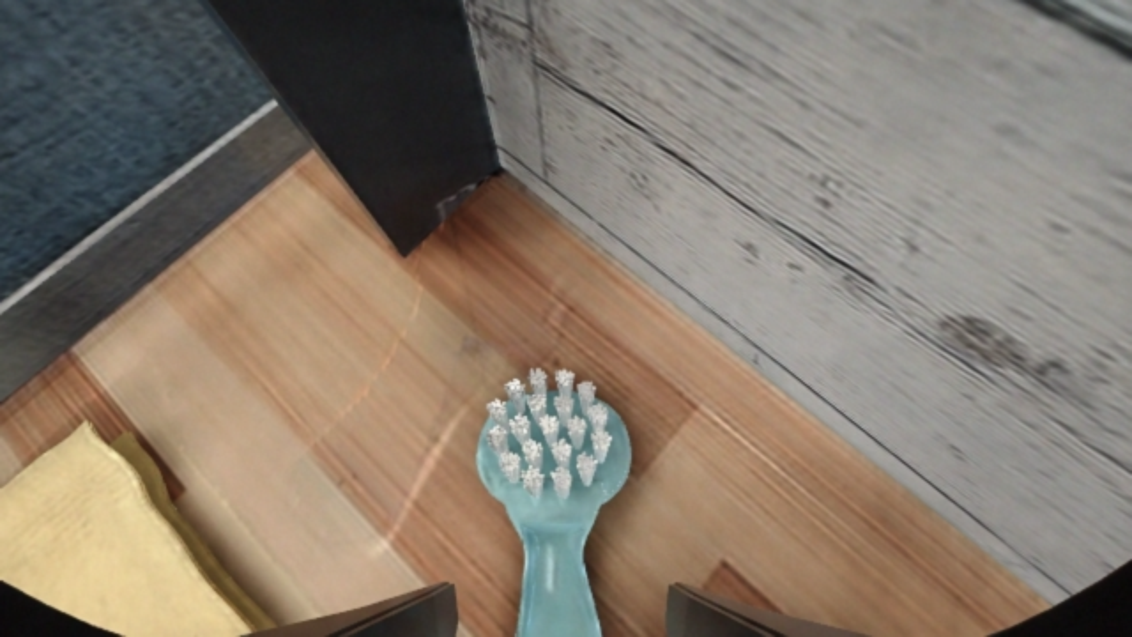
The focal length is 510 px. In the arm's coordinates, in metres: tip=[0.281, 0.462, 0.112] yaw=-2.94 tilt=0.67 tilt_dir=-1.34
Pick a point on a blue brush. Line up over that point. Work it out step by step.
Blue brush: pixel (545, 494)
Going straight down, the gripper lands at: (564, 579)
Gap right in the picture ≈ -0.005 m
Gap up in the picture ≈ 0.021 m
Picture right, in the arm's axes = (cos(yaw), sin(yaw)) = (cos(-2.94), sin(-2.94)) = (-0.980, -0.200)
Picture up, in the arm's axes = (-sin(yaw), cos(yaw)) = (0.200, -0.980)
Move = gap right × picture right + gap up × picture up = -0.005 × (-0.980, -0.200) + 0.021 × (0.200, -0.980) = (0.009, -0.020) m
New position = tip + move = (0.281, 0.462) + (0.009, -0.020) = (0.290, 0.442) m
Distance to move = √(0.009² + (-0.020)²) = 0.022 m
Already lined up (within 0.02 m)? 0.022 ≥ 0.02, so no
